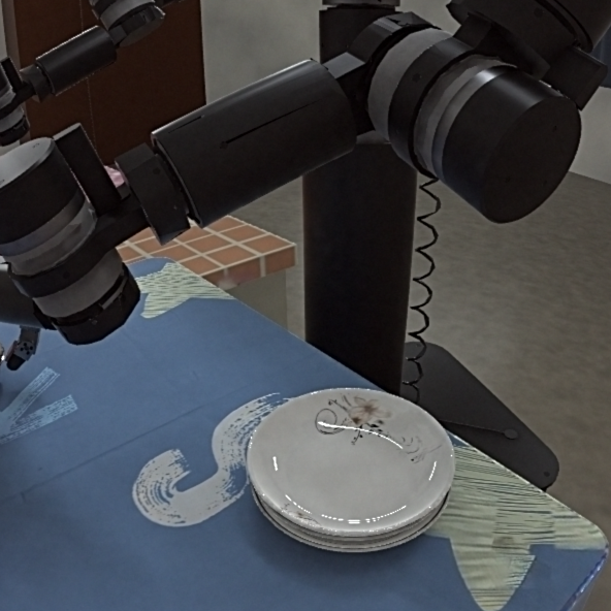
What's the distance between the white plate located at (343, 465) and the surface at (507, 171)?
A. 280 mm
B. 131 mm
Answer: A. 280 mm
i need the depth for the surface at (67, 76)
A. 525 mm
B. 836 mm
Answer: B. 836 mm
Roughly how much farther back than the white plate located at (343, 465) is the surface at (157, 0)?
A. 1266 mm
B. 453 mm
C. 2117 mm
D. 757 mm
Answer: B. 453 mm
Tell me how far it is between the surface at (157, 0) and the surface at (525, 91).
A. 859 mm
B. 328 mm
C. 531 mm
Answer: A. 859 mm
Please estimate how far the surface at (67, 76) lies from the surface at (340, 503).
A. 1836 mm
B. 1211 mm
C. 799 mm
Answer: C. 799 mm
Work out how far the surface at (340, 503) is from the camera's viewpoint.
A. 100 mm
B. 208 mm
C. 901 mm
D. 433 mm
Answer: D. 433 mm
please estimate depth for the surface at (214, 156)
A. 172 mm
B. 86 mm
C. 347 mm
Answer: C. 347 mm
